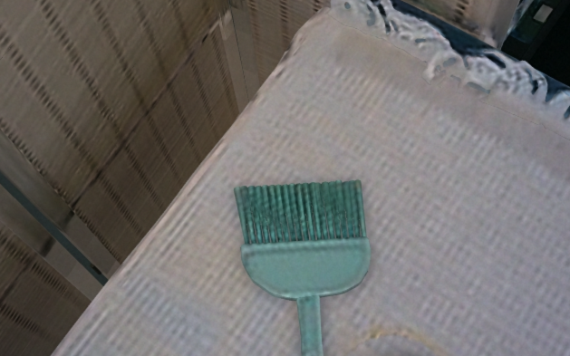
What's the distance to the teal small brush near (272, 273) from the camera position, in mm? About 680 mm
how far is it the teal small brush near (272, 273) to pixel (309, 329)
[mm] About 61 mm
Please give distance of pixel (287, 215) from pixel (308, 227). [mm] About 23 mm
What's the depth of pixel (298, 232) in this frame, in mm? About 696 mm
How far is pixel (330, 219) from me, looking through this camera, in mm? About 699 mm
